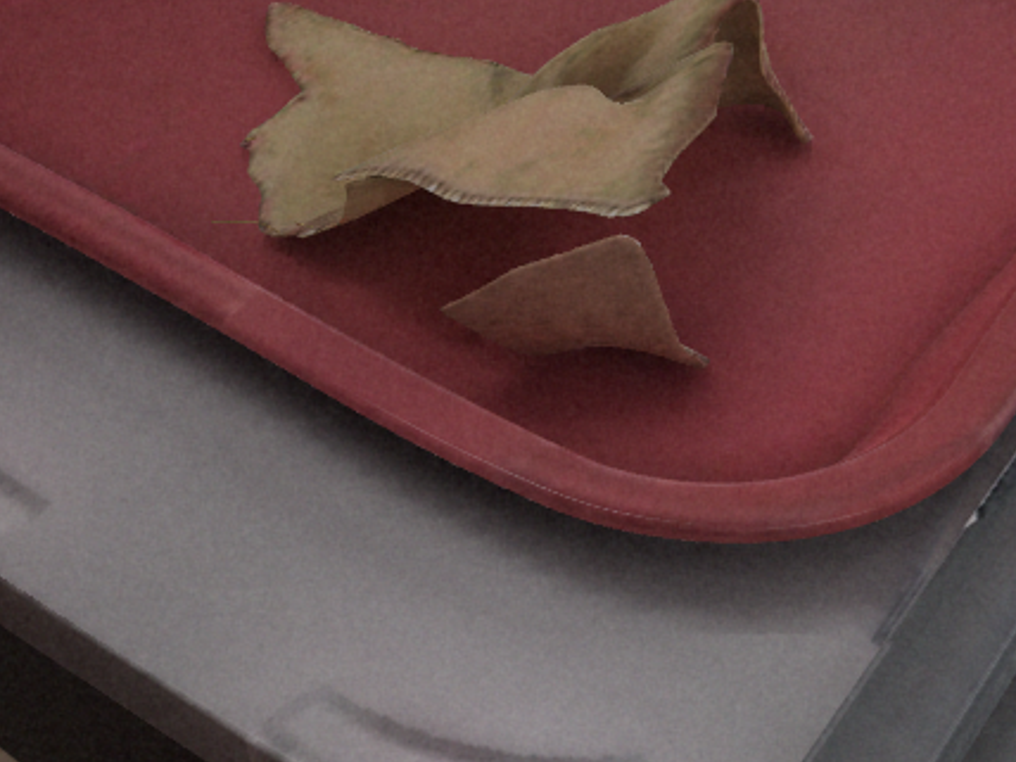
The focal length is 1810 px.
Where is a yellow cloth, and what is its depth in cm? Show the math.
Pixel: (402, 122)
Edges: (263, 121), (782, 91)
Size in the image = √((782 - 263)² + (121 - 91)²) = 520 px
Actual size ≈ 10.9 cm
Depth = focal length × actual size / size in the image = 1810 × 10.9 / 520 = 37.9 cm
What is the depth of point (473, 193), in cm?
30.1
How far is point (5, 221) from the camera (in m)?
0.374
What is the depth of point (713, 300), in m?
0.337
